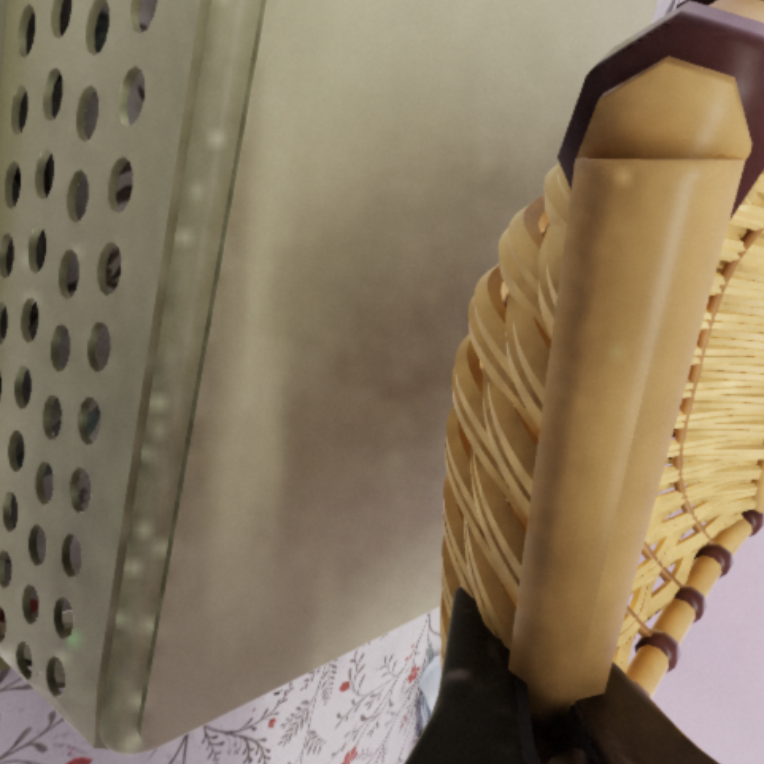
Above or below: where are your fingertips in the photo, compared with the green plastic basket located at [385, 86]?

Below.

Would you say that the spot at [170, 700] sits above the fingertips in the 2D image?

No.

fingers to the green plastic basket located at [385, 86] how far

107 millimetres.

